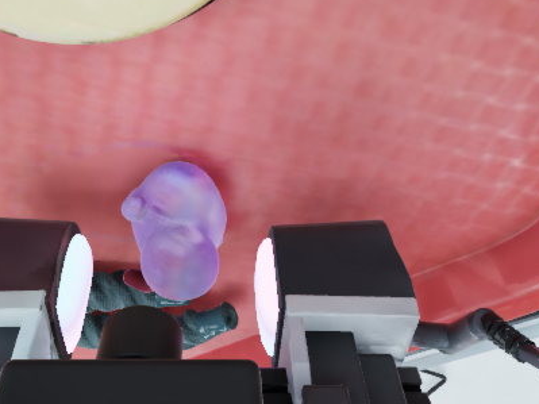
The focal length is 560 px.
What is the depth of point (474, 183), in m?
0.16
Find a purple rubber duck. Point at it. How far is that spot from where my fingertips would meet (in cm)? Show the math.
Where the fingertips would meet: at (175, 232), depth ≈ 14.7 cm
Purple rubber duck: at (180, 246), depth ≈ 13.5 cm
Forward = object depth − fingertip depth = 13.5 − 14.7 = -1.2 cm
Right of the fingertips ≈ 0.2 cm
Down from the fingertips ≈ 0.2 cm
Total distance = √(forward² + right² + down²) = √((-1.2)² + 0.2² + 0.2²) = 1.2 cm
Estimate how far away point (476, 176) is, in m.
0.16
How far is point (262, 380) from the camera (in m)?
0.11
